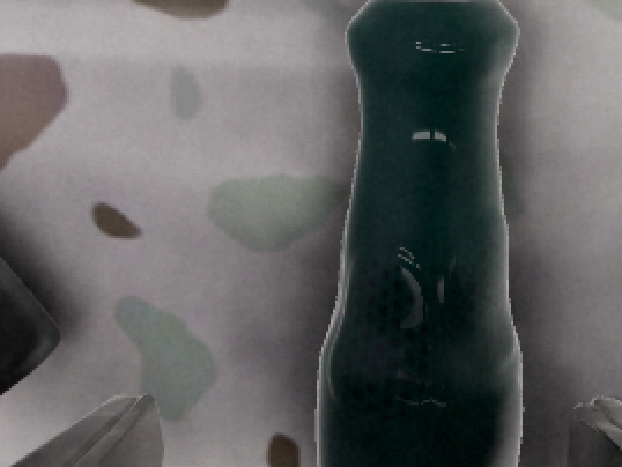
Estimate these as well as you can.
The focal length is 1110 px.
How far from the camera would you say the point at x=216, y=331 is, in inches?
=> 6.7in.
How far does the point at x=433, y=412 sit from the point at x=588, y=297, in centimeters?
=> 3.2cm.
